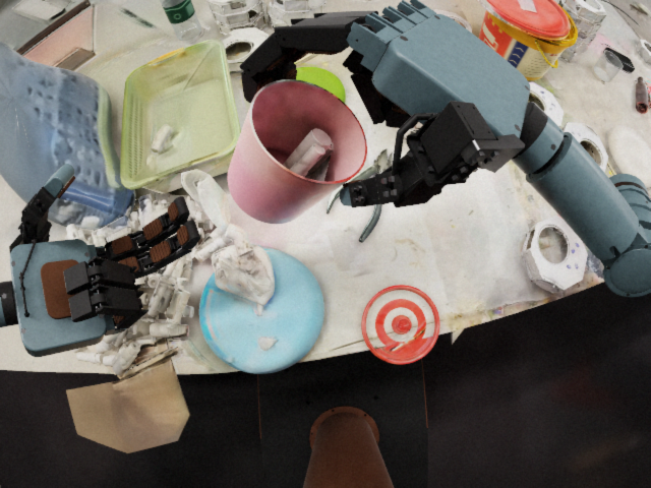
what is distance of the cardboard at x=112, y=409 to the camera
The cardboard at x=112, y=409 sits about 44 cm away.
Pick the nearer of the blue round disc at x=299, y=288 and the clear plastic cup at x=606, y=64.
The blue round disc, I think.
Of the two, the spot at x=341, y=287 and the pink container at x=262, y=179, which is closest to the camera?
The nearer one is the pink container at x=262, y=179.
